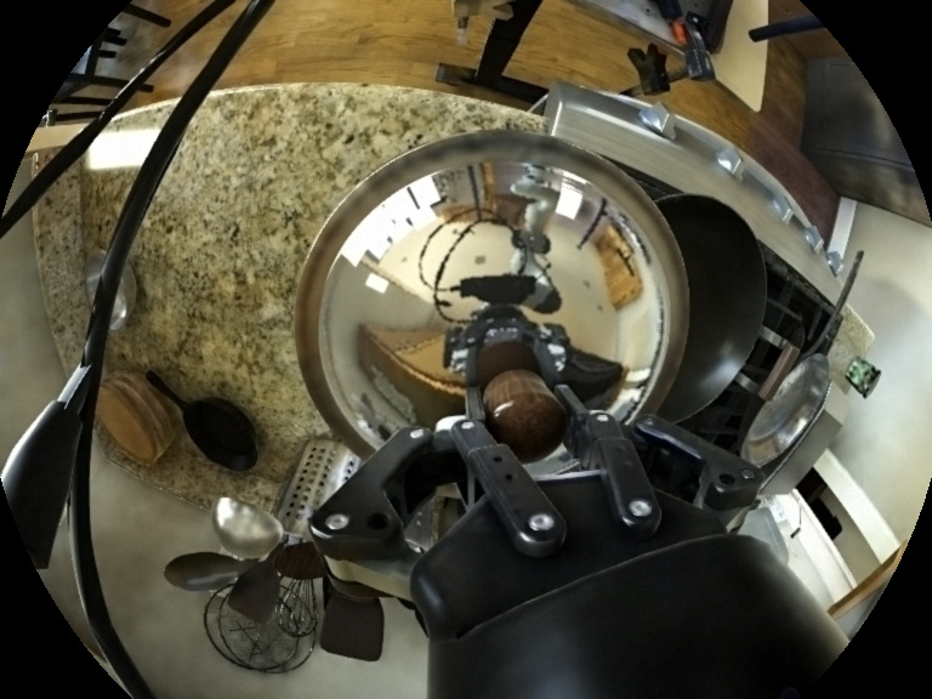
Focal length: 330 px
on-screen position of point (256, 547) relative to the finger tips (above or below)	below
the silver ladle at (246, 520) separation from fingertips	28.1 cm
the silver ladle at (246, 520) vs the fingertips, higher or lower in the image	lower
